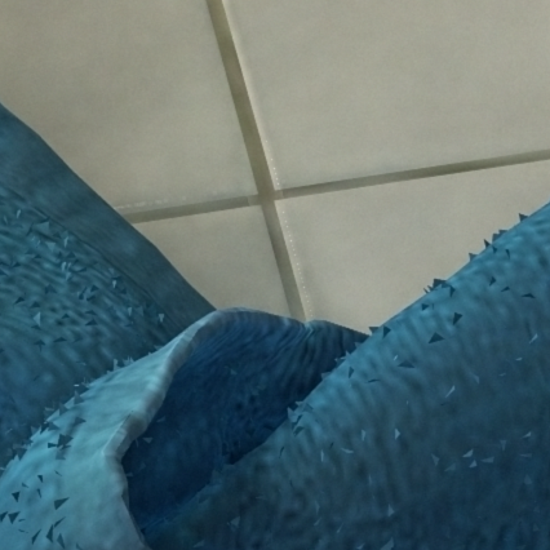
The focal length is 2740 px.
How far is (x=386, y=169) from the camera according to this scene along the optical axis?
1.620ft

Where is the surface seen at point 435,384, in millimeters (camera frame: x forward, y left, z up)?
(369, -22, -15)

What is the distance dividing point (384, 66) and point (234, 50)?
2.9 cm

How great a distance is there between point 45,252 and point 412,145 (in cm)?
11.2

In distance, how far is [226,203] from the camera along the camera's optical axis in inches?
19.26

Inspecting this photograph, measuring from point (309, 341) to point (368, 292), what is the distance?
0.301 feet

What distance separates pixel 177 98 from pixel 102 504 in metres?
0.179

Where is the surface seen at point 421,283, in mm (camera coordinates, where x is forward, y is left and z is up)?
(473, -25, -1)

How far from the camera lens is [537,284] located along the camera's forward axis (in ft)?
1.239

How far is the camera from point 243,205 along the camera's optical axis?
1.603 ft

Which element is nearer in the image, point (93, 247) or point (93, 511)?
point (93, 511)

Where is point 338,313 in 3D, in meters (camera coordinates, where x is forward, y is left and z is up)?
(0.469, -0.011, -0.007)

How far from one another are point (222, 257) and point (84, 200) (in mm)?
61

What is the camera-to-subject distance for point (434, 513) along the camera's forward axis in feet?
1.215

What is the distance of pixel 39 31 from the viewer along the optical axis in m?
0.522

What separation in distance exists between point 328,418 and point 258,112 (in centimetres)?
14.7

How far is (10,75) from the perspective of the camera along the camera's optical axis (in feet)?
1.685

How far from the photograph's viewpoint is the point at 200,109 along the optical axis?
506mm

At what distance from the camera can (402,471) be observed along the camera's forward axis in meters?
0.367
